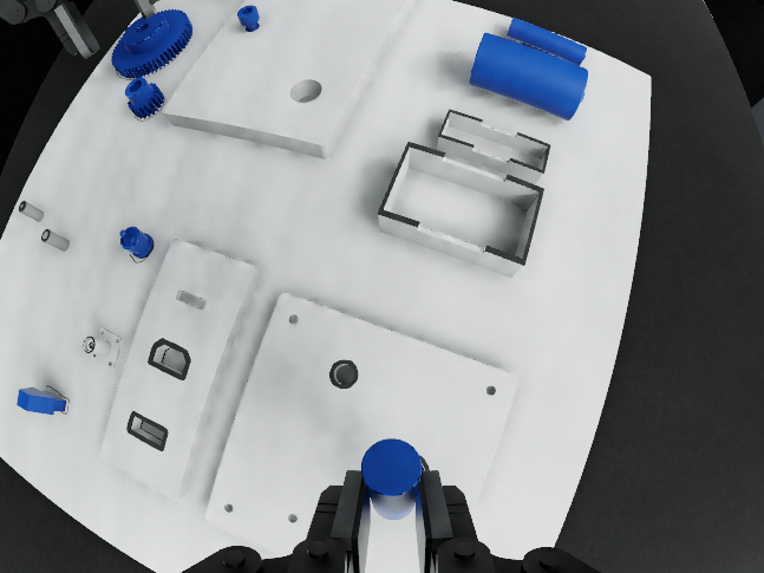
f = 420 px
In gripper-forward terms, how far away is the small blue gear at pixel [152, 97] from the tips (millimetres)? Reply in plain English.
About 109 millimetres, forward only.

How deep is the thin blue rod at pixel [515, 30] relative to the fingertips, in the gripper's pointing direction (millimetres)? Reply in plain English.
The thin blue rod is 123 millimetres ahead.

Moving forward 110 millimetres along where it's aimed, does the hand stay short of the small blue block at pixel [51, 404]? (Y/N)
N

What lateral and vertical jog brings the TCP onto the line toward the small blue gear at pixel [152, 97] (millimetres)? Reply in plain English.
Move 145 millimetres to the left and 178 millimetres up.

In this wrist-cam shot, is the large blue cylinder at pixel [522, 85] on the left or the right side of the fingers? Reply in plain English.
Pretty sure it's right.

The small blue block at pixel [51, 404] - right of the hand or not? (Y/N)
N

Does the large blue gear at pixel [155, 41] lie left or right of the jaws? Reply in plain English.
I'm going with left.

